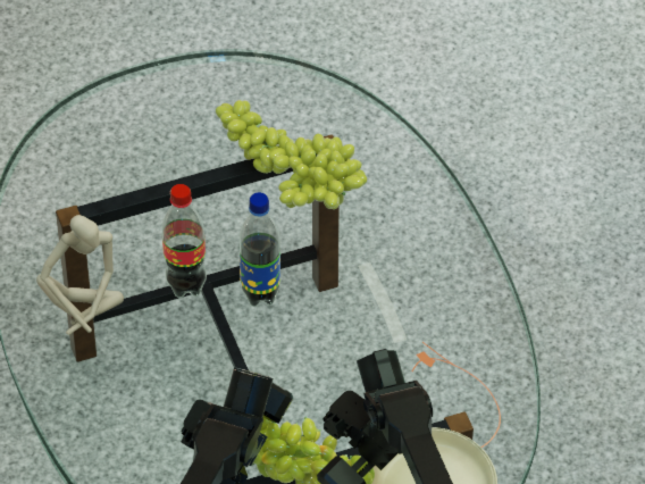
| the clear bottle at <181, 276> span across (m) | 0.06 |
